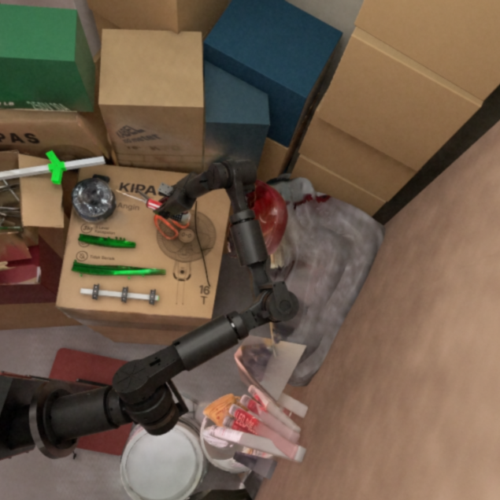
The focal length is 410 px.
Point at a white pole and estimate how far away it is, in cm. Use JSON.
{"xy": [124, 293], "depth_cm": 132.5}
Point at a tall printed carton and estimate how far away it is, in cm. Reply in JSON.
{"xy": [166, 90], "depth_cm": 117.7}
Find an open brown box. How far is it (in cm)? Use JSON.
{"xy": [13, 247], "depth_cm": 128.3}
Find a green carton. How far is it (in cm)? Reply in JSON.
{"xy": [20, 43], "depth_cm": 103.0}
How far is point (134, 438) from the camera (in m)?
1.82
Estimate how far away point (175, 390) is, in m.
0.89
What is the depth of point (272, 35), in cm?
127.8
